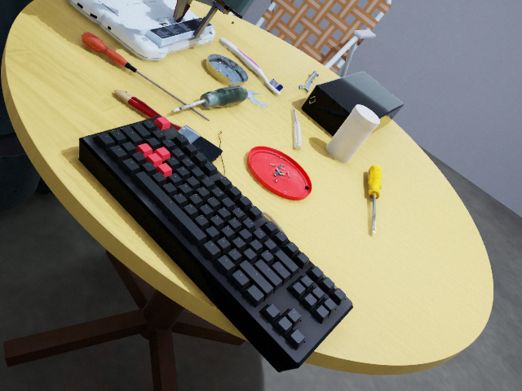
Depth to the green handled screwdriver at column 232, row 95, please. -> It's 0.94 meters away.
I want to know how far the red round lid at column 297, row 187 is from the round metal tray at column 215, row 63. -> Looks like 0.35 meters.
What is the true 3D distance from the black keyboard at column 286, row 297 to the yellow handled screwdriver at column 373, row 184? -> 0.44 meters or so.
